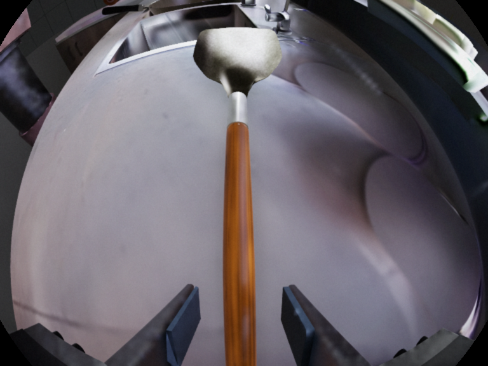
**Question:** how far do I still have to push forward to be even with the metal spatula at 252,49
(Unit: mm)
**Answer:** 76 mm.

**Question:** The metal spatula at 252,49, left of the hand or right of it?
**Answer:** Right.

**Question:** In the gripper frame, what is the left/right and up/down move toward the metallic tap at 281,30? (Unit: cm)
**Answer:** Right by 7.4 cm, up by 38.8 cm.

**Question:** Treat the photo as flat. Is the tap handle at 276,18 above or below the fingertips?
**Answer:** Above.

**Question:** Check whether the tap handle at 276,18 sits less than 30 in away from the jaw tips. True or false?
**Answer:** True.

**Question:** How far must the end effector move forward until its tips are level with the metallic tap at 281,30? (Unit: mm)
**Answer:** 148 mm.

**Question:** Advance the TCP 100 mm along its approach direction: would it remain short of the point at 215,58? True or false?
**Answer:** False.

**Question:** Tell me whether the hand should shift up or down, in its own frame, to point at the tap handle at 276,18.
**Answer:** Up.

